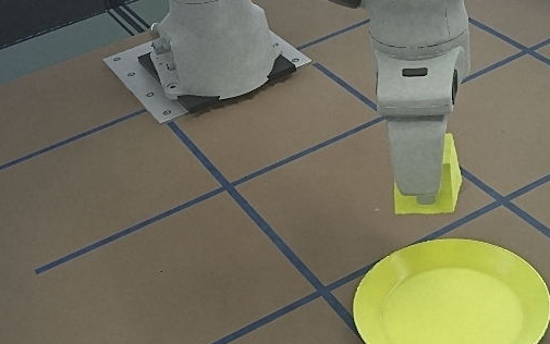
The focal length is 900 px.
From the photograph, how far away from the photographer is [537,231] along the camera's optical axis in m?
0.956

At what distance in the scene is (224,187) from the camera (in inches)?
43.83

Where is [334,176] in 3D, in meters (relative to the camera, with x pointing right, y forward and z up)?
(0.073, 1.095, -0.006)

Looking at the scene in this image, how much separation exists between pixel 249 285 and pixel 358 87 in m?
0.407

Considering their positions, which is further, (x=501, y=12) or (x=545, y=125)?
(x=501, y=12)

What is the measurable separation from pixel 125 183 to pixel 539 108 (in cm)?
53.7

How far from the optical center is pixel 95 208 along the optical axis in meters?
1.122

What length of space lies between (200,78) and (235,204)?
252mm

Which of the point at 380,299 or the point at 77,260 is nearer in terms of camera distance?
the point at 380,299

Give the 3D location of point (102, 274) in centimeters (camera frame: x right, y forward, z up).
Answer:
(-19.3, 101.5, -11.5)

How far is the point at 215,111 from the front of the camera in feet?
4.157

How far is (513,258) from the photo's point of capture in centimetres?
90.0

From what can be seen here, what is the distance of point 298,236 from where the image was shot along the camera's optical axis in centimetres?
101.4

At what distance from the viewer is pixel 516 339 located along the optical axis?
2.738 feet

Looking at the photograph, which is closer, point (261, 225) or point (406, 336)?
point (406, 336)

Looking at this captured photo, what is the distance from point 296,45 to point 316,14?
103 millimetres

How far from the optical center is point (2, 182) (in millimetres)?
1205

